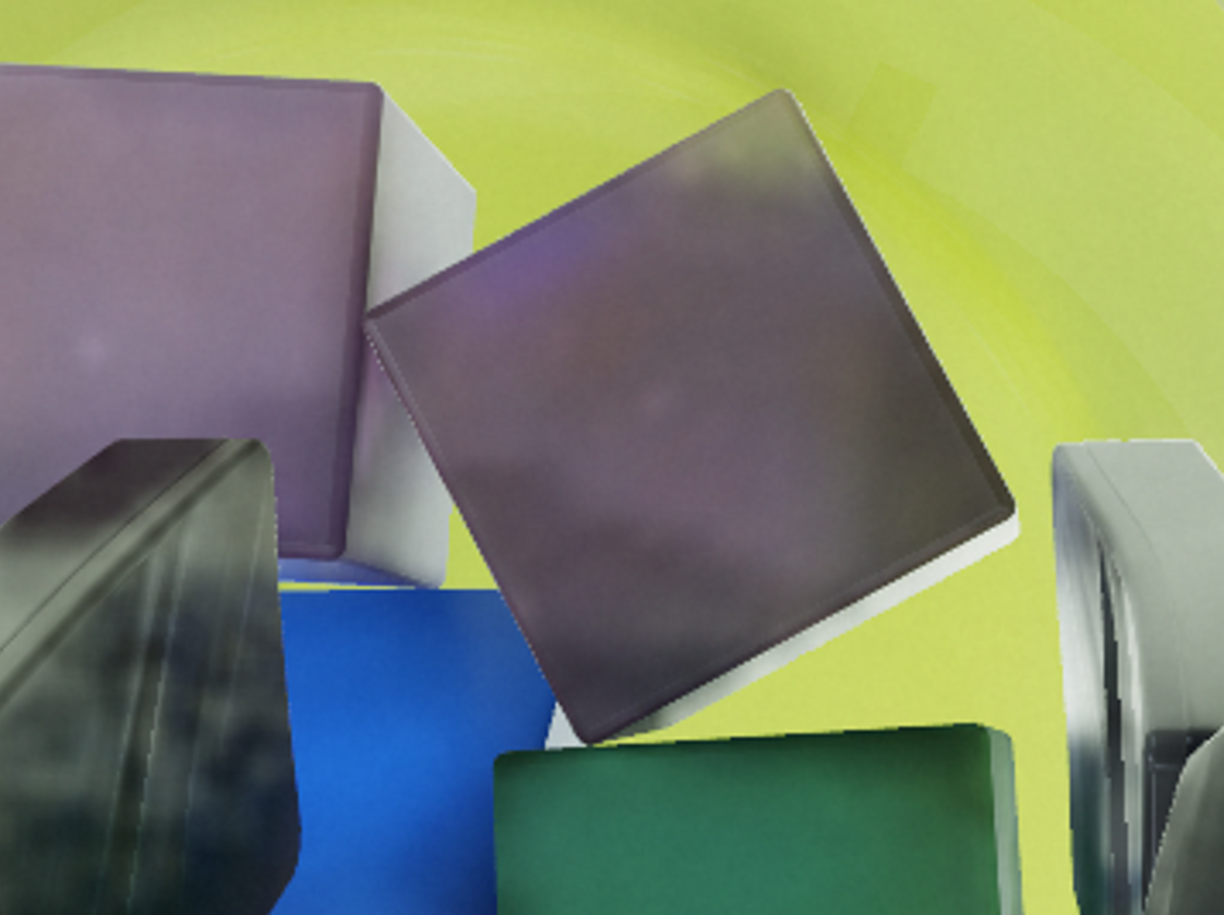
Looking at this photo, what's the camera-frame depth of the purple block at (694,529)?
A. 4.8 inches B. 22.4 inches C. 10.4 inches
A
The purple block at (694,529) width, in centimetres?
2.5 centimetres
